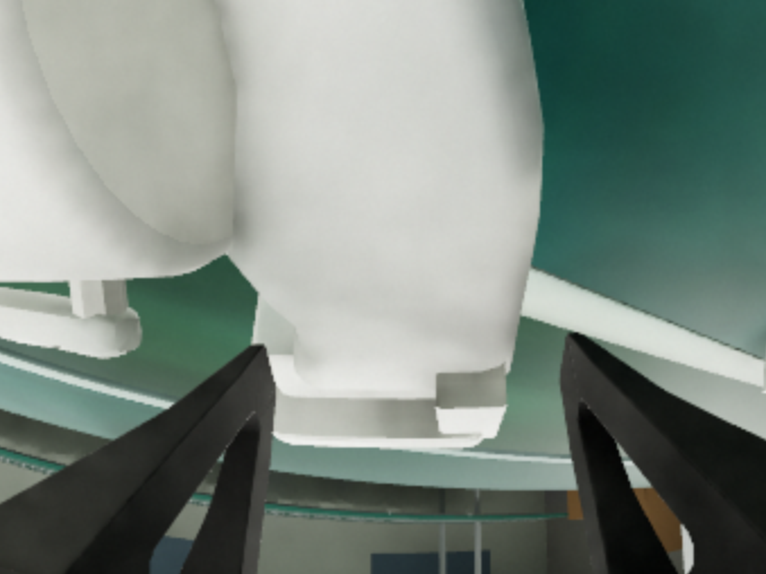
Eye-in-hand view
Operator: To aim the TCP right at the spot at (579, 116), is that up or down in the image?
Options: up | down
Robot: up
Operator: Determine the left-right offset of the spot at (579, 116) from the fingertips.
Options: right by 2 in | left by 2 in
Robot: right by 2 in
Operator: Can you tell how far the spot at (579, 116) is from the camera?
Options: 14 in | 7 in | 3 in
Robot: 7 in
